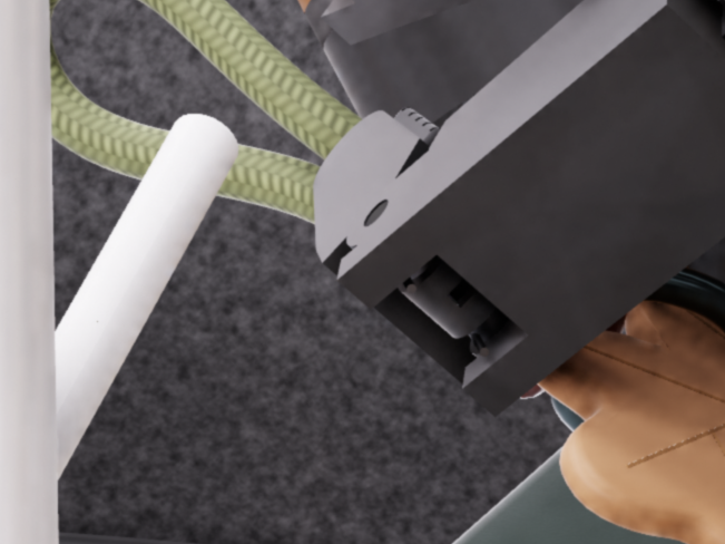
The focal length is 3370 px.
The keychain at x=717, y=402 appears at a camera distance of 15.6 inches.
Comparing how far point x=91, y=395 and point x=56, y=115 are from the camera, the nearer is point x=91, y=395.
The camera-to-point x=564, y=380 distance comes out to 15.2 inches.
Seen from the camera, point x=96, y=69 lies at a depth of 51.3 inches.
